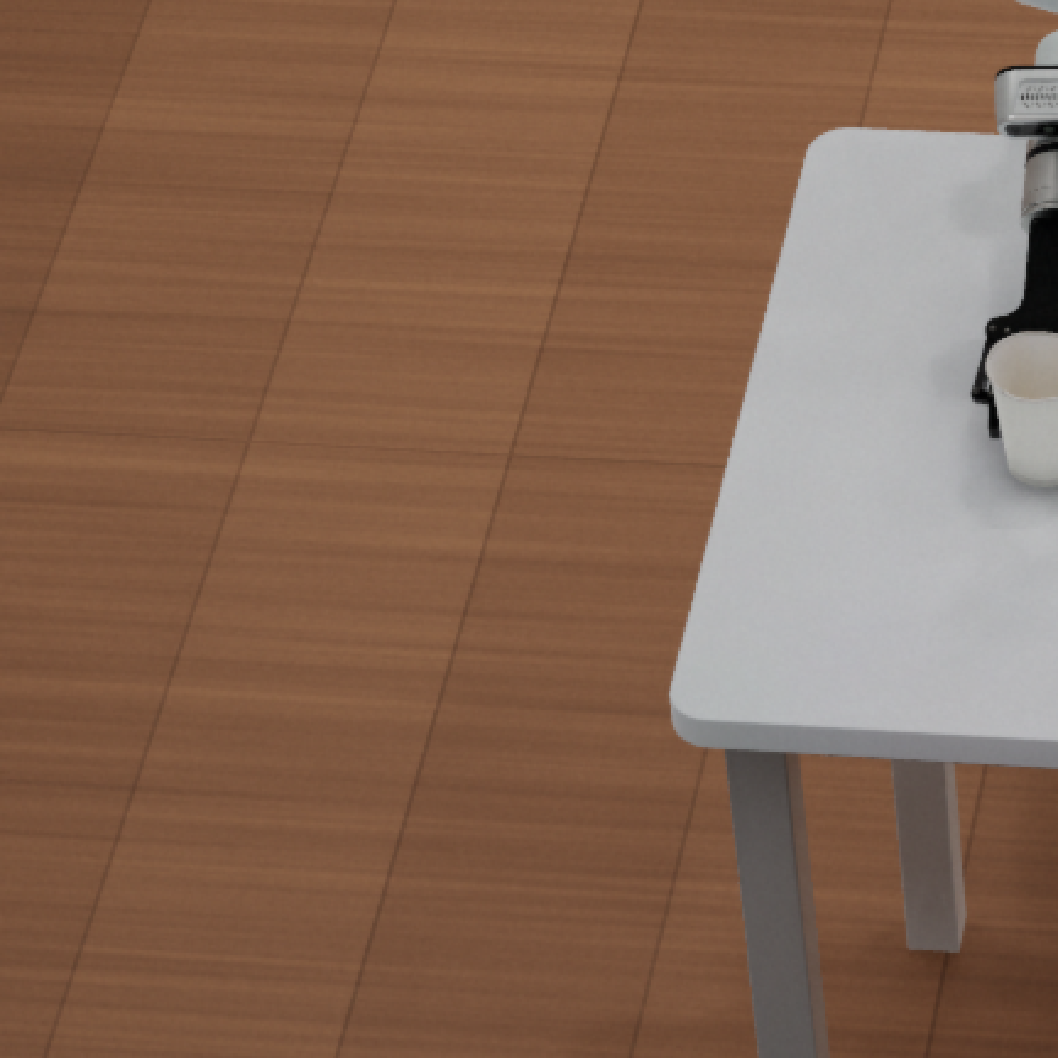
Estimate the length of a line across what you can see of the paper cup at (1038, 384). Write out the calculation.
Physical size ~ 9.9 cm
Endpoints: (1026, 481), (1045, 330)
Apparent size = sqrt((1045 - 1026)**2 + (481 - 330)**2) = 152 px
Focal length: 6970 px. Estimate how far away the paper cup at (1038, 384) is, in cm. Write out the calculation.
Distance from the camera = focal length * physical size / apparent size = 6970 * 9.9 / 152 = 454.0 cm
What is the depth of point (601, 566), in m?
5.62
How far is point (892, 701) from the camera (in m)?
4.40
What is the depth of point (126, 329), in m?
5.88
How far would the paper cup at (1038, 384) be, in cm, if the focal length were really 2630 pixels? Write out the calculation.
Distance from the camera = focal length * physical size / apparent size = 2630 * 9.9 / 152 = 171.3 cm
